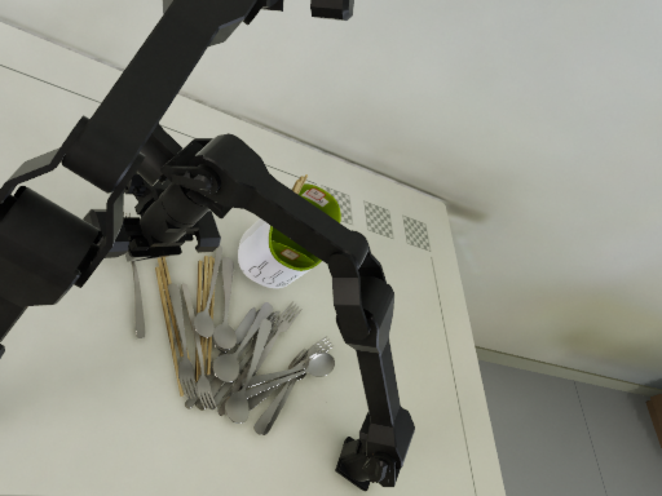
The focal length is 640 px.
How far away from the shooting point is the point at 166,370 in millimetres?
913

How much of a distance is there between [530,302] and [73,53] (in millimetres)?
1662

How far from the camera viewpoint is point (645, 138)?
1.441m

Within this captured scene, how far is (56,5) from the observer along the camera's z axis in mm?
1001

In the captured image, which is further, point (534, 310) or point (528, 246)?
point (534, 310)

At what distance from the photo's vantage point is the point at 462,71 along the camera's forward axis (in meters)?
1.206

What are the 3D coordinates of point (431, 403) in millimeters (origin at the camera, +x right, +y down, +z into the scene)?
(190, 296, 1224)

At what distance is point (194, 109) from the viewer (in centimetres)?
118.3

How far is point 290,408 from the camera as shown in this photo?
101.6 cm

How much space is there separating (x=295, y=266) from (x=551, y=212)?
90.0 cm

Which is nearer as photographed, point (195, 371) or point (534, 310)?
point (195, 371)

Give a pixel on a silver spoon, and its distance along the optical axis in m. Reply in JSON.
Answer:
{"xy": [321, 368], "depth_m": 1.060}

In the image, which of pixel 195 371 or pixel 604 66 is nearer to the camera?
pixel 195 371

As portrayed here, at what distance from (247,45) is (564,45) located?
0.572m

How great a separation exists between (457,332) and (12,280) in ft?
3.403

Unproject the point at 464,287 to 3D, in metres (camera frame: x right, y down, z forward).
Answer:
(0.423, 0.125, 2.038)

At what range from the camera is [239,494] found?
35.37 inches

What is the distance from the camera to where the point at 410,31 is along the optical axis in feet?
3.643
